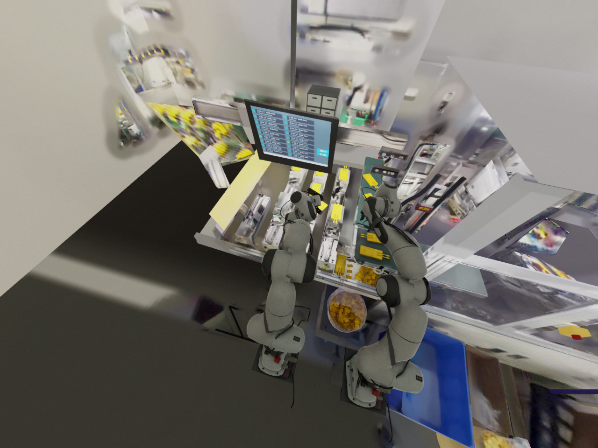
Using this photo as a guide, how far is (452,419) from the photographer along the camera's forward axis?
1.133 metres

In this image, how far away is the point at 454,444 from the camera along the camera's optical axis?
1215 millimetres

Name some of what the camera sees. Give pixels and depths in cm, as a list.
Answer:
- green conveyor (374, 245): 131.0 cm
- monitor (302, 113): 120.2 cm

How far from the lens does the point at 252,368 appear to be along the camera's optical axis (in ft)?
3.437

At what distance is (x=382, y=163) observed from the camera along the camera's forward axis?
185.8cm

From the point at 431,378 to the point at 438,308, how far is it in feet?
1.708

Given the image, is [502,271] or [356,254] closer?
[502,271]

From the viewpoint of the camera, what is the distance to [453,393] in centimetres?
119.0

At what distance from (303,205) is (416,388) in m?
0.878

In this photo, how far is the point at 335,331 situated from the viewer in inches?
56.72

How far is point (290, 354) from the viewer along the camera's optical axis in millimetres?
1075

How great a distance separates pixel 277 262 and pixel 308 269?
11.4 cm

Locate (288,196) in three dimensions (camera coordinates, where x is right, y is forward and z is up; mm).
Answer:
(-82, 1517, 212)

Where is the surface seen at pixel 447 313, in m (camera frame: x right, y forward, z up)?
(0.933, 1.225, -0.564)

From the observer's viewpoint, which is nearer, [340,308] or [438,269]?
[438,269]

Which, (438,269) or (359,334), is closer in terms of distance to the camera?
(438,269)

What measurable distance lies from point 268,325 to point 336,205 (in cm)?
97.2

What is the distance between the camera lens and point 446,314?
124.1 cm
